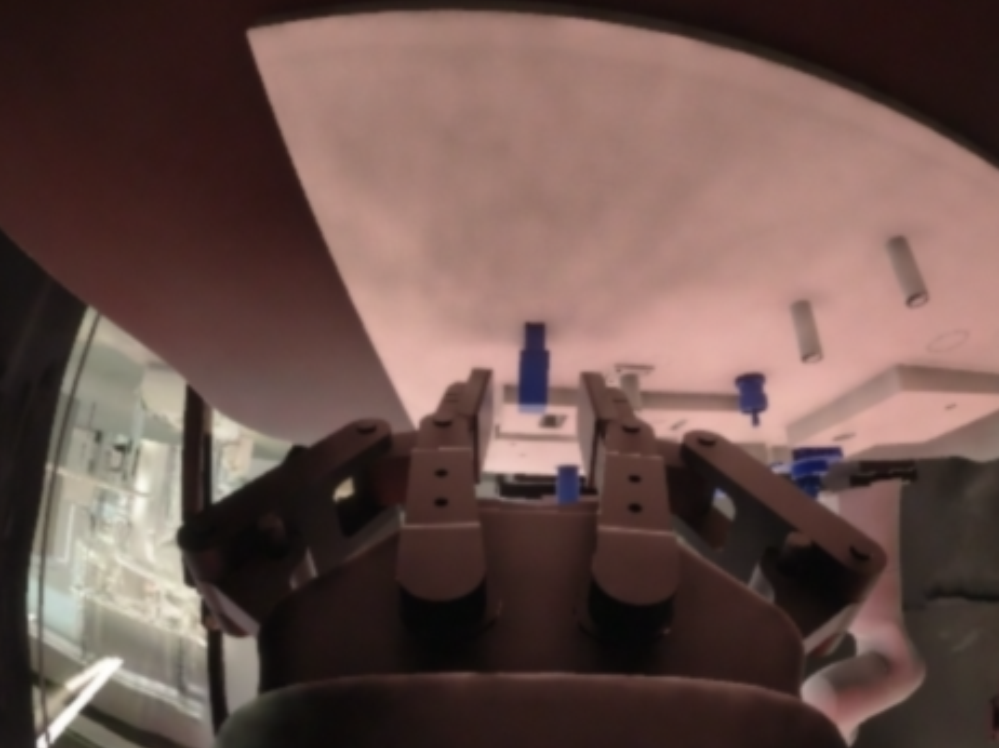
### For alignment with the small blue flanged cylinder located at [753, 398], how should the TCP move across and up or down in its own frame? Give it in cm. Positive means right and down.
[9.2, 1.1]

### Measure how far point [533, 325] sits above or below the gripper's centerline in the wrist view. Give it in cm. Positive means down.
-2.5

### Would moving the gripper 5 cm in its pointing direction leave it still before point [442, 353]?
no

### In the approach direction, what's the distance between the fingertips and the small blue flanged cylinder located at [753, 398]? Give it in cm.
2.9

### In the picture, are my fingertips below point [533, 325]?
yes

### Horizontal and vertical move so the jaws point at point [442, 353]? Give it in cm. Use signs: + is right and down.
[-3.6, -0.8]

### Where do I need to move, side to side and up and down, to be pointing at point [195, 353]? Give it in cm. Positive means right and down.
[-16.7, -0.3]

